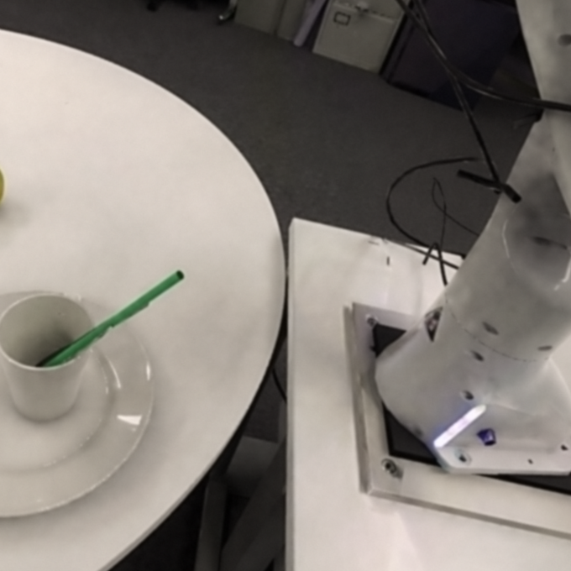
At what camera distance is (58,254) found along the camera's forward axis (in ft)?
2.283

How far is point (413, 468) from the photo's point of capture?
59.4cm

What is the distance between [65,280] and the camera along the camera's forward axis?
670mm

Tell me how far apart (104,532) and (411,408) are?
0.328 m

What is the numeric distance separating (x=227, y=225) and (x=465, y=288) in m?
0.425

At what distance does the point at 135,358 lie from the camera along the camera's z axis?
0.594m

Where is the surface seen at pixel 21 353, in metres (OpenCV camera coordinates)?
(-0.269, 0.068, 0.519)

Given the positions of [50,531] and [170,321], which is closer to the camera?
[50,531]

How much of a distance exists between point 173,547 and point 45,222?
80.8cm

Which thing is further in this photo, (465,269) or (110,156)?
(110,156)

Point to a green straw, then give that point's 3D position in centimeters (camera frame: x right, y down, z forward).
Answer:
(179,276), at (-8.6, -0.8, 41.4)

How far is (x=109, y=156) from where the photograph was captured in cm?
87.8

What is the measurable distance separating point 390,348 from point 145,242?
14.57 inches

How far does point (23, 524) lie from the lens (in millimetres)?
475

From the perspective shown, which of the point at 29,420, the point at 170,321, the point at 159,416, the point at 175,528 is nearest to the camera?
the point at 29,420

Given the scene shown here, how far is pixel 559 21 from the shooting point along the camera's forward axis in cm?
34.6

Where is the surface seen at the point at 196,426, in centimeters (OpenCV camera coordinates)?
(-10.1, 15.2, 59.5)

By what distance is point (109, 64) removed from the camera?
1.109 meters
